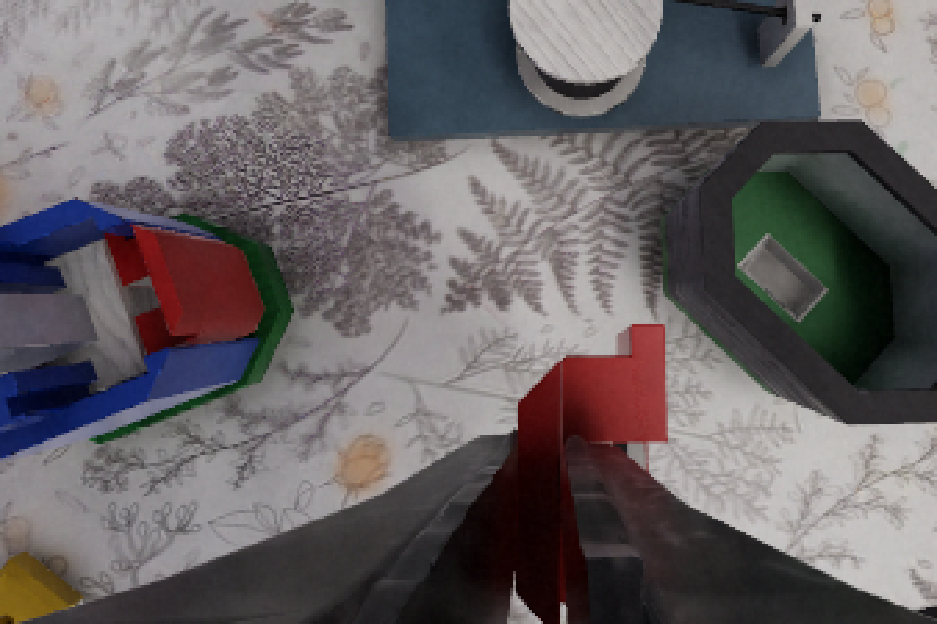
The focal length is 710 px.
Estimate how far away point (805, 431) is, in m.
0.274
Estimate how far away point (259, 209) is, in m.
0.278
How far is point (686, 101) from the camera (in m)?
0.275
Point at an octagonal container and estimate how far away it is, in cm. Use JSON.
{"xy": [857, 328], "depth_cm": 26.5}
